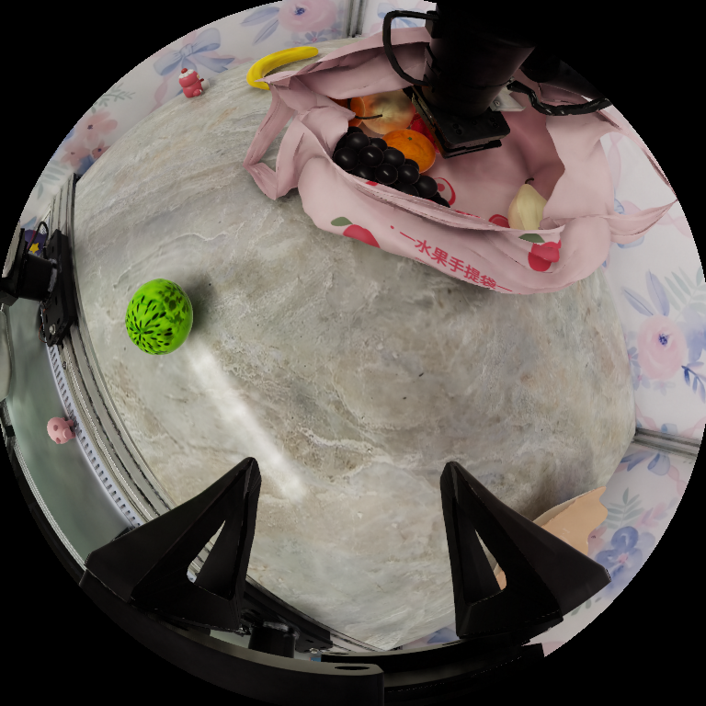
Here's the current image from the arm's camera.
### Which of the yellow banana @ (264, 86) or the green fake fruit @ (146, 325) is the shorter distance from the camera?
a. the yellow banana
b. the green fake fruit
b

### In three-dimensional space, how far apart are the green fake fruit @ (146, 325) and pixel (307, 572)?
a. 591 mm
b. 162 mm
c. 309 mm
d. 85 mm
c

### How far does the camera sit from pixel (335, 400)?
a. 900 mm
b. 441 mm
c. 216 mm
c

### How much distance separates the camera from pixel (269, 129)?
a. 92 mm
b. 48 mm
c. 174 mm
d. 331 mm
c

